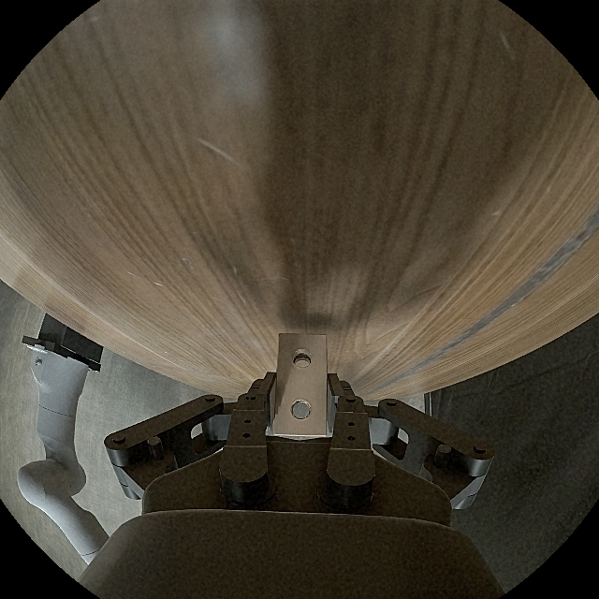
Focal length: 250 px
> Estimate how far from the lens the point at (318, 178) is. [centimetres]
7.1
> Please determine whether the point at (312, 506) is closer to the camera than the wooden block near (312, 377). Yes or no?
yes
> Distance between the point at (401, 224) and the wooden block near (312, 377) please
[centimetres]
9.6
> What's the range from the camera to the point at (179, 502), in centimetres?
4.1
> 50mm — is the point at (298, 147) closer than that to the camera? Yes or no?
no
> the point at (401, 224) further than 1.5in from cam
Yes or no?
yes
